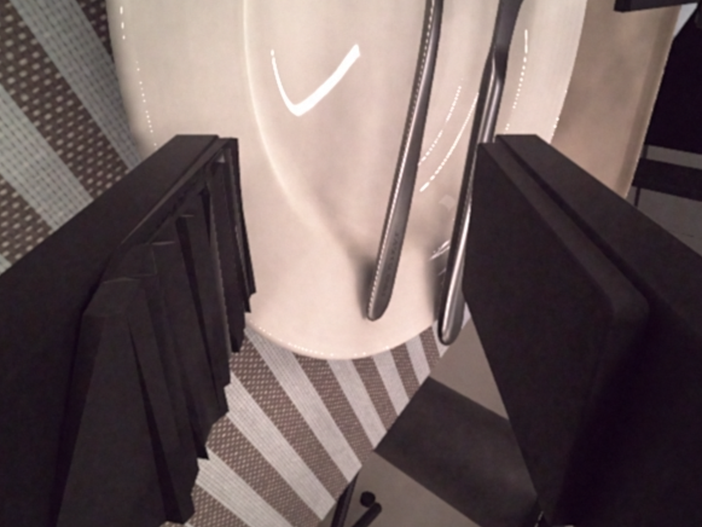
Let me know the depth of pixel <529, 104>. No need to be exact. Answer in a sentence. -> Pixel <529, 104> appears at a camera distance of 22 centimeters.
How much distance separates the camera from the silver fork seen at <382, 274>? No need to be exact. Answer in a sentence. -> The depth at the silver fork seen at <382, 274> is 16 centimeters.
Please report the distance between the lens and pixel <466, 39>. No need to be exact. Answer in a sentence. -> The camera is separated from pixel <466, 39> by 20 centimeters.
Tell me the distance between the camera and pixel <218, 198>. No need to be exact. Answer in a sentence. -> Relative to the camera, pixel <218, 198> sits at a depth of 7 centimeters.
So how far is pixel <344, 106> from the silver fork seen at <382, 274>? No need to be exact. Answer in a sentence. -> From pixel <344, 106> to the silver fork seen at <382, 274> it is 5 centimeters.
